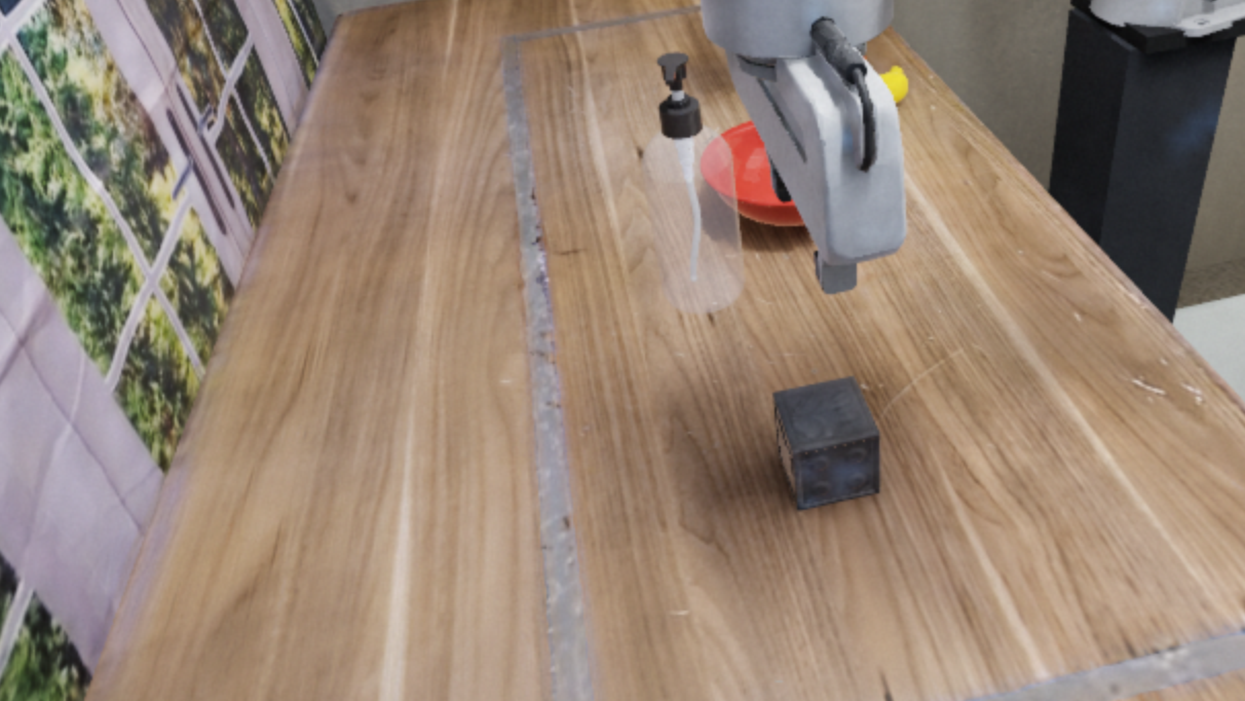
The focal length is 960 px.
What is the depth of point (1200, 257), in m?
2.12
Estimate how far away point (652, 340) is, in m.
0.75
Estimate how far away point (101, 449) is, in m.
0.61
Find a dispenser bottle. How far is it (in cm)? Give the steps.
Pixel: (697, 262)
Endpoints: (668, 53), (711, 312)
Apparent size = sqrt((711 - 668)**2 + (312 - 53)**2) = 263 px
Actual size ~ 20.8 cm
Distance from the camera = focal length * actual size / apparent size = 960 * 20.8 / 263 = 75.9 cm
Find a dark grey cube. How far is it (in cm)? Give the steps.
Pixel: (849, 451)
Endpoints: (815, 383), (841, 501)
Apparent size = sqrt((841 - 815)**2 + (501 - 383)**2) = 121 px
Actual size ~ 7.6 cm
Distance from the camera = focal length * actual size / apparent size = 960 * 7.6 / 121 = 60.3 cm
